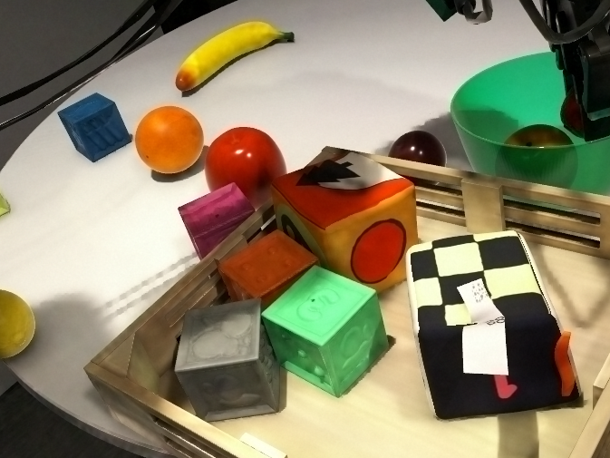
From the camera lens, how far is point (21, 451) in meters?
1.503

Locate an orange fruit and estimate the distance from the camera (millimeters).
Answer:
(179,142), 718 millimeters

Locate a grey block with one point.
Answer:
[209, 368]

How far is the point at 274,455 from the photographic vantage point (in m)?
0.372

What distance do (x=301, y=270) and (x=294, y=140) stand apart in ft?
0.979

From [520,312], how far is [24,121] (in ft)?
4.664

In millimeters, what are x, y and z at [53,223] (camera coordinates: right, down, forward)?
(-263, -6, 737)

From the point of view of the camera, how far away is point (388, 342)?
484 millimetres

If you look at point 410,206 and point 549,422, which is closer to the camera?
point 549,422

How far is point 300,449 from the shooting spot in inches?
16.95

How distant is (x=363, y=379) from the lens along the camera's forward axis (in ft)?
1.519

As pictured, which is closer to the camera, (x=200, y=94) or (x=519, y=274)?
(x=519, y=274)

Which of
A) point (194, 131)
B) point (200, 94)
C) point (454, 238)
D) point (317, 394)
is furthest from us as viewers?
point (200, 94)

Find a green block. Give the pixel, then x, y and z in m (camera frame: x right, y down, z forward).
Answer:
(322, 350), at (0.010, 0.074, 0.428)

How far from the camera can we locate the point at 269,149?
638 millimetres

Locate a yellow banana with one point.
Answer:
[212, 56]

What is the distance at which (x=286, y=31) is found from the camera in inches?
40.18

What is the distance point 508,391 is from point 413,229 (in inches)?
5.84

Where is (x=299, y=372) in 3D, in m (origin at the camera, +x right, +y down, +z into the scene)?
(-0.004, 0.097, 0.476)

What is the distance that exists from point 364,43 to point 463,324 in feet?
2.011

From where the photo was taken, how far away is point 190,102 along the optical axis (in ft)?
2.953
